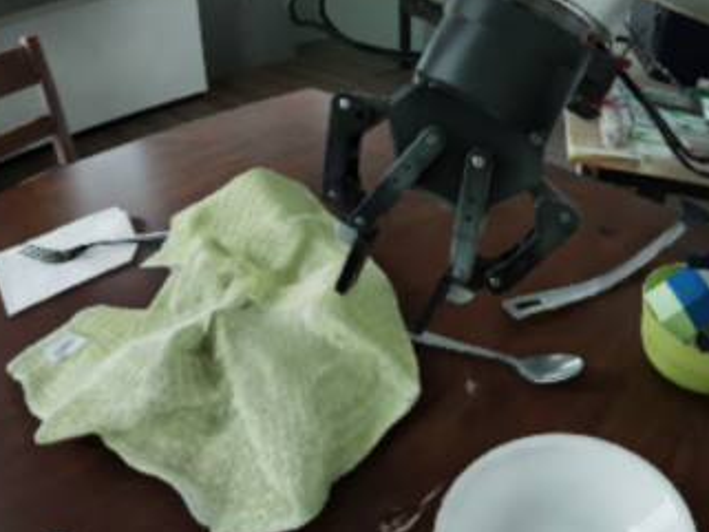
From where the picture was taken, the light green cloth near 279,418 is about 31.5 centimetres away.
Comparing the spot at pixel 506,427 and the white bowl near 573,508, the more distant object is the spot at pixel 506,427.
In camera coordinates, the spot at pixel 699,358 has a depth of 30.9 centimetres.
